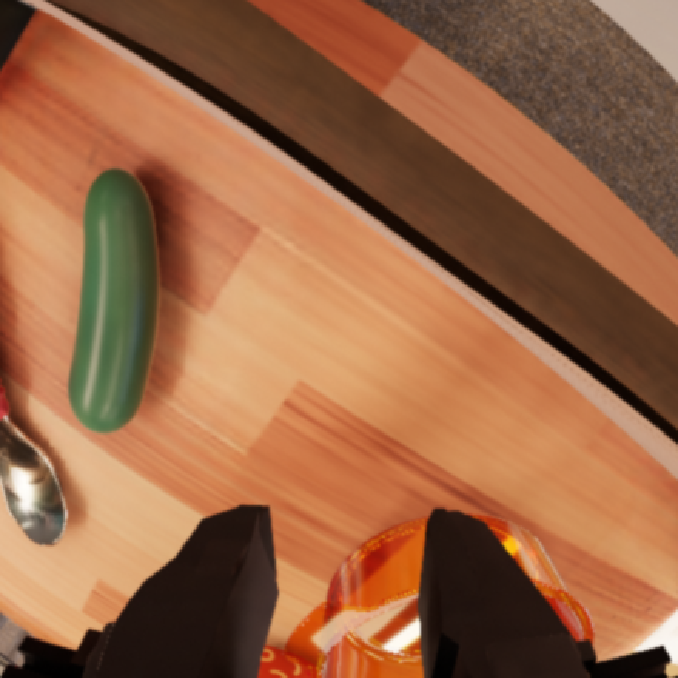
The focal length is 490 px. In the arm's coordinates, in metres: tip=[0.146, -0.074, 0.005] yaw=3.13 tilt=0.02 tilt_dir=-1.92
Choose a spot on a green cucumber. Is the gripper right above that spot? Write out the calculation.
Green cucumber: at (114, 227)
Going straight down, the gripper lands at: (346, 435)
Offset right in the picture: about -0.055 m
Offset up in the picture: about 0.061 m
Picture right, in the arm's axes = (cos(yaw), sin(yaw)) = (cos(3.13), sin(3.13)) = (-1.000, 0.012)
Picture up, in the arm's axes = (-sin(yaw), cos(yaw)) = (-0.012, -1.000)
Move = offset right * picture right + offset up * picture up = -0.055 * (-1.000, 0.012) + 0.061 * (-0.012, -1.000) = (0.054, -0.062) m
Goal = tip + move = (0.146, -0.074) + (0.054, -0.062) = (0.200, -0.136) m
Distance to move = sqrt(0.054^2 + (-0.062)^2) = 0.082 m
Lined up (within 0.02 m)? 0.082 >= 0.02, so no
